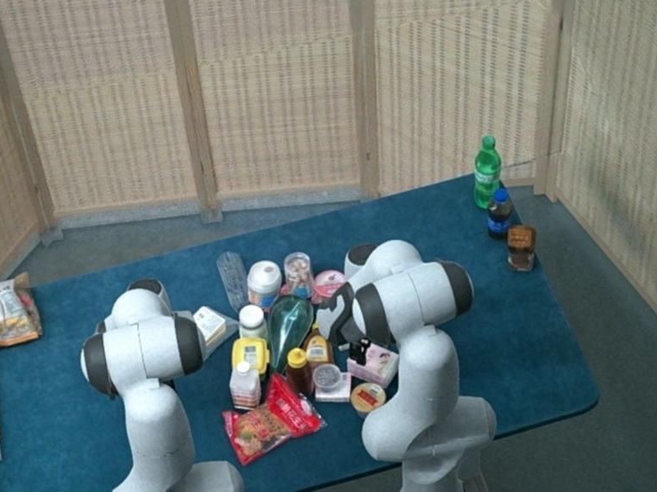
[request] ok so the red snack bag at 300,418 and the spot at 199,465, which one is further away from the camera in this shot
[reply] The red snack bag at 300,418.
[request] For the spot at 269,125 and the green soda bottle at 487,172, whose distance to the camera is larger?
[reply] The spot at 269,125.
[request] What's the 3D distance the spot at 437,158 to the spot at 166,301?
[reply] 164 cm.
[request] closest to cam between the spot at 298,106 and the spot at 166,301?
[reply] The spot at 166,301.
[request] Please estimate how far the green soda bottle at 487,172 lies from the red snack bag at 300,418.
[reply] 74 cm.
